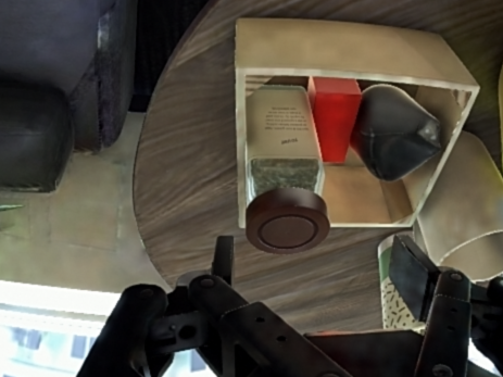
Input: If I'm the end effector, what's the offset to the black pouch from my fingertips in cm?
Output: right 6.5; up 3.6; forward 6.9
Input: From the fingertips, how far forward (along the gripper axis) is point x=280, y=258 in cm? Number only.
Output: 22.9
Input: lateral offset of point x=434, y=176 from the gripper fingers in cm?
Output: right 9.4
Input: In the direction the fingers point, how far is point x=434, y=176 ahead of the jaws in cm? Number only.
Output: 7.2
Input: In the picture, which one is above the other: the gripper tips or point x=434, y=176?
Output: point x=434, y=176
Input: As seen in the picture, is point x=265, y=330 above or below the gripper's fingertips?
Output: below
